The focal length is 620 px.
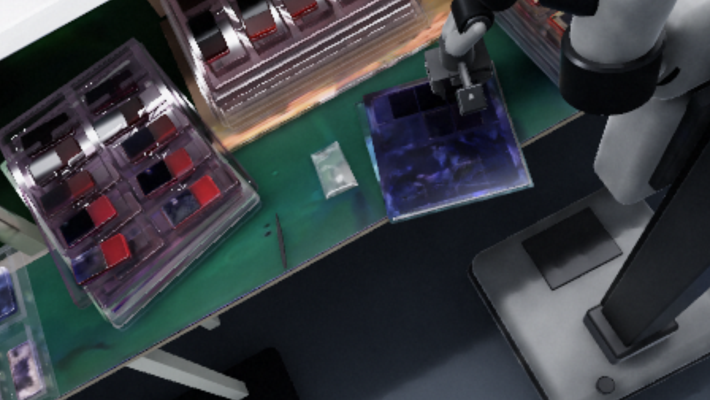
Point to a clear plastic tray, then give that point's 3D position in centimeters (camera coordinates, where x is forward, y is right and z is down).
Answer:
(156,86), at (119.4, -38.0, -21.5)

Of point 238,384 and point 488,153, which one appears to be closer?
point 488,153

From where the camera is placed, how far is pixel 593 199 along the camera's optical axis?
1.618 metres

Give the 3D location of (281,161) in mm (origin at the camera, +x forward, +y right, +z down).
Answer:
(1192, -141, -73)

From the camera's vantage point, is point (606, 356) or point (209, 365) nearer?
point (606, 356)

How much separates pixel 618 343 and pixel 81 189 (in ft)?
3.833

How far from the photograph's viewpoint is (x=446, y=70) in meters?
1.060

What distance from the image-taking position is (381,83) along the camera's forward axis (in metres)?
1.218

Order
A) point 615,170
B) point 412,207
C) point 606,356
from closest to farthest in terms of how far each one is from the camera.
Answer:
1. point 615,170
2. point 412,207
3. point 606,356

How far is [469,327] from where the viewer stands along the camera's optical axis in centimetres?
172.9

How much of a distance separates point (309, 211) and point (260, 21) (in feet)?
1.143

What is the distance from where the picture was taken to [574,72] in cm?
61.8

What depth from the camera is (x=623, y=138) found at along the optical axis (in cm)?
83.5

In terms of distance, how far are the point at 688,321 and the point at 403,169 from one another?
0.842 meters

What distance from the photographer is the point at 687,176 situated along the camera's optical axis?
0.800 metres

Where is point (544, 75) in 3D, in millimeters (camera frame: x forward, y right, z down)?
(1152, 347, -226)

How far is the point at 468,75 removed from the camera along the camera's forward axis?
1026mm

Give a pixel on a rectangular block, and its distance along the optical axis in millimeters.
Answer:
[140, 142], 1148 millimeters

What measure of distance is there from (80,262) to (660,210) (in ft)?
3.110

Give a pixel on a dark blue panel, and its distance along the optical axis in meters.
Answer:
(419, 183), 1.097 meters
